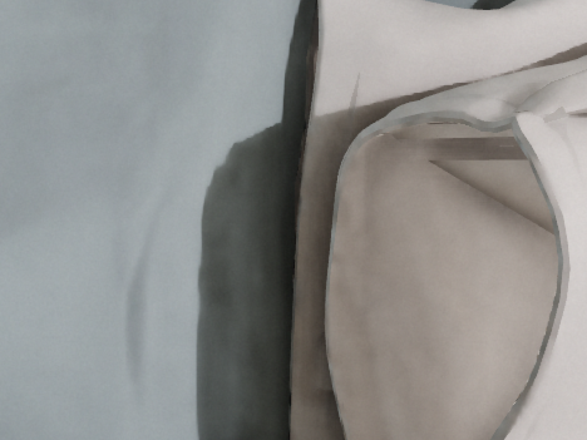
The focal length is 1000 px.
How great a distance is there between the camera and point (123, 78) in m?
0.125

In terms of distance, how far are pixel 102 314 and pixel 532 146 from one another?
5.8 cm

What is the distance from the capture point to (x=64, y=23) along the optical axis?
0.113 m

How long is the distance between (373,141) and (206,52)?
1.13 inches

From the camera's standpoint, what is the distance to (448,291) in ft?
0.516

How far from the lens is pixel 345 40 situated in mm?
161

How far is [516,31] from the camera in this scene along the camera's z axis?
0.169 metres

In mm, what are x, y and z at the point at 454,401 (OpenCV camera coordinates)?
(25, 28, 154)

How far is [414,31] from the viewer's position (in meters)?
0.163

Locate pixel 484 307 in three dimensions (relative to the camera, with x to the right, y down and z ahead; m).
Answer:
(0.031, 0.014, 0.159)

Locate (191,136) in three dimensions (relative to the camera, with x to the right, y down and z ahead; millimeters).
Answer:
(-15, -12, 142)

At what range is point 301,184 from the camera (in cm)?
16.3

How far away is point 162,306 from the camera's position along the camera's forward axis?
5.59 inches

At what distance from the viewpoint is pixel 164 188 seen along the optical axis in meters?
0.139
